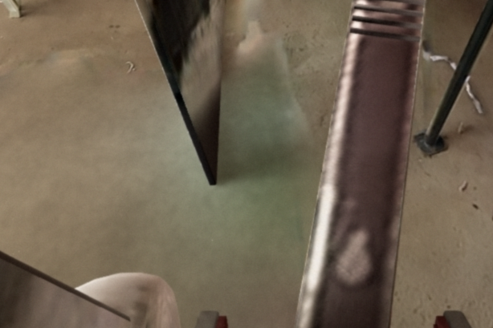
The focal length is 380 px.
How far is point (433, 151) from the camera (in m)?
1.079
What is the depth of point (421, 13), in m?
0.123
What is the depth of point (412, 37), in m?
0.121
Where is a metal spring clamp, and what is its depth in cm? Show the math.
Position in the image: (327, 307)
Opposite edges: (318, 190), (404, 199)
Apparent size = sqrt((404 - 318)**2 + (199 - 190)**2) = 86 px
Real size ~ 2.4 cm
Depth = focal length * real size / apparent size = 380 * 2.4 / 86 = 10.6 cm
